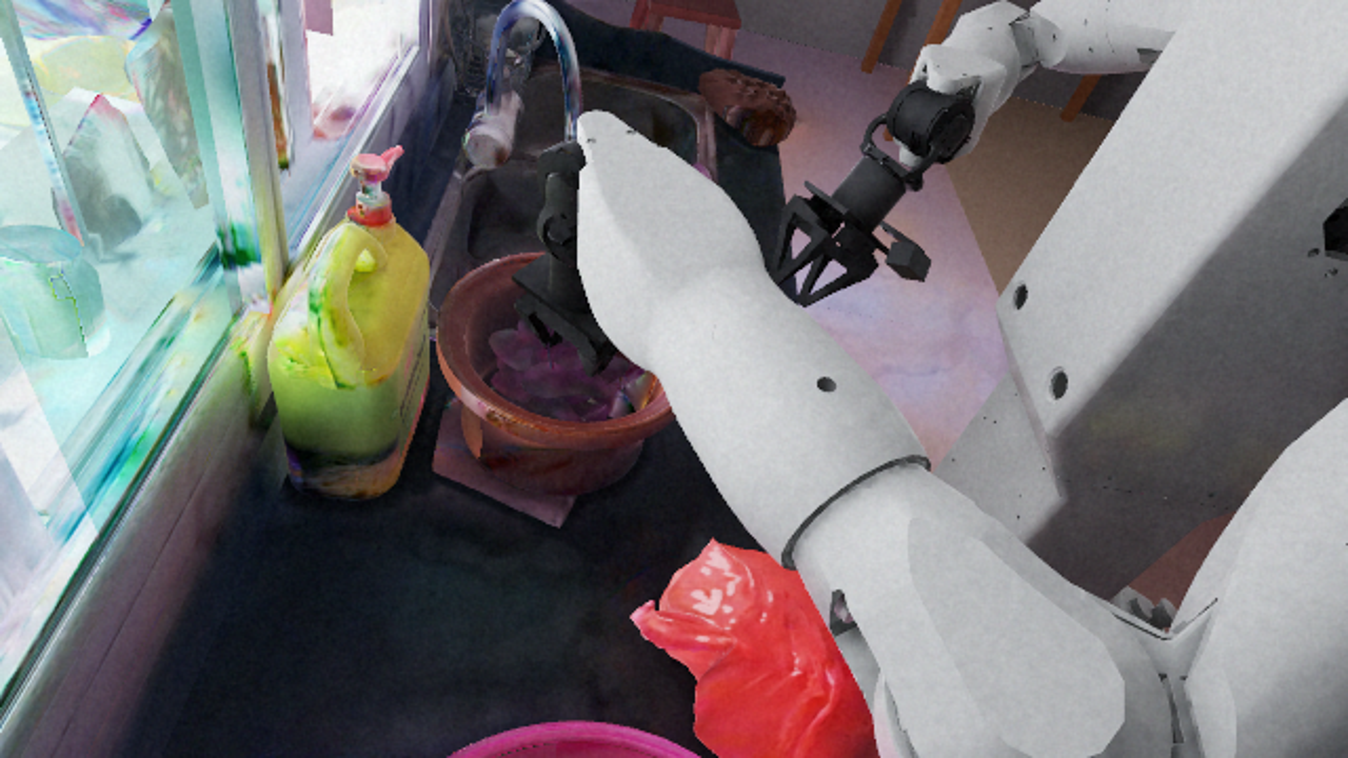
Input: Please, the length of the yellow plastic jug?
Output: about 27.0 centimetres
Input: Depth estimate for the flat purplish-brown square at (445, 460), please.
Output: about 85.6 centimetres
